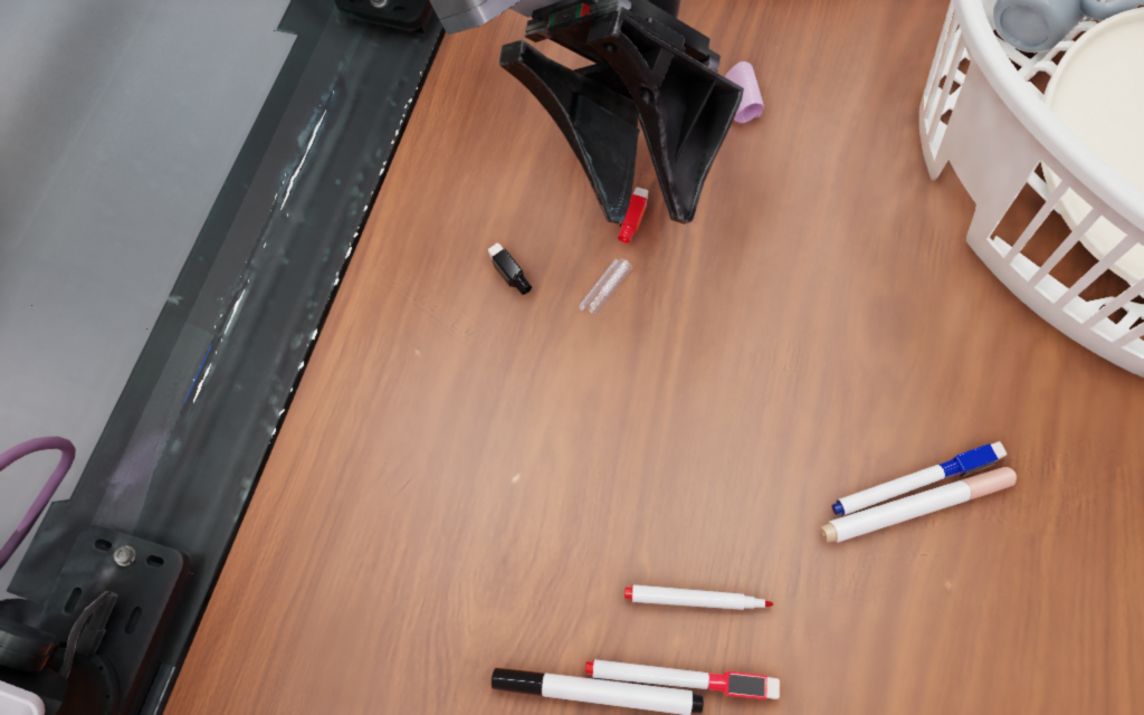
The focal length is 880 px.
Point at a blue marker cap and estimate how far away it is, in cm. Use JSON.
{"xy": [969, 461], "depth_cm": 53.8}
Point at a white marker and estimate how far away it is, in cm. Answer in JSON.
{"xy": [901, 509], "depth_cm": 53.1}
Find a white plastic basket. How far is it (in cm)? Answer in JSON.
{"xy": [1014, 112], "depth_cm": 45.9}
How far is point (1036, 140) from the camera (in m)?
0.47
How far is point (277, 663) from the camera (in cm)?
53.2
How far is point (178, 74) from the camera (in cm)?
68.2
